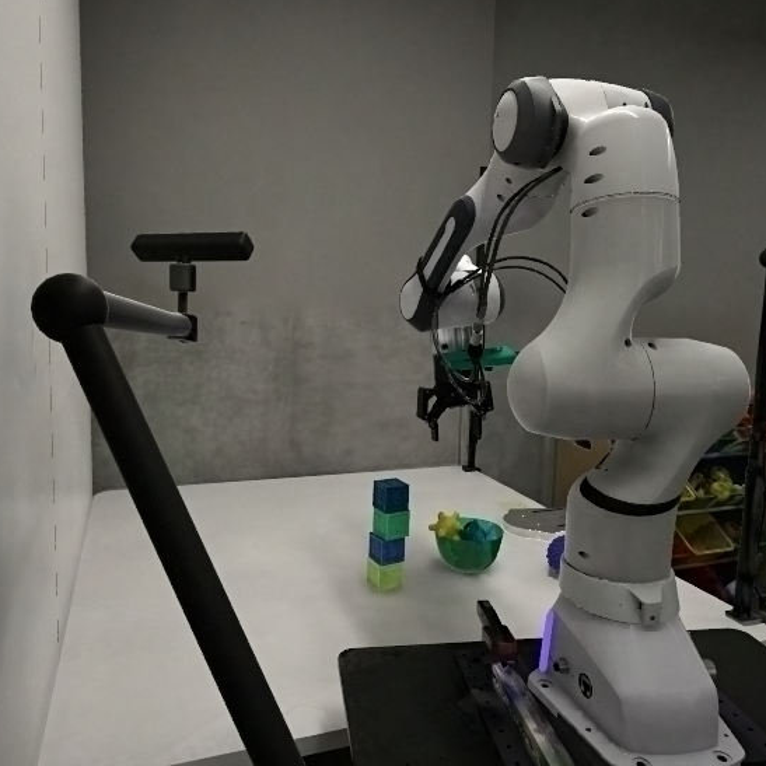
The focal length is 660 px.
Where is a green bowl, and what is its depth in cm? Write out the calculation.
Location: (468, 553)
Edge pixels: (440, 553), (499, 545)
Size in the image = sqrt((499 - 440)^2 + (553 - 545)^2) = 60 px
Physical size: about 12.8 cm
Depth = focal length * physical size / size in the image = 660 * 12.8 / 60 = 140.8 cm
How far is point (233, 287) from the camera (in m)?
1.989
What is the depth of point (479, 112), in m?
2.190
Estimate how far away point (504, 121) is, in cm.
76.3
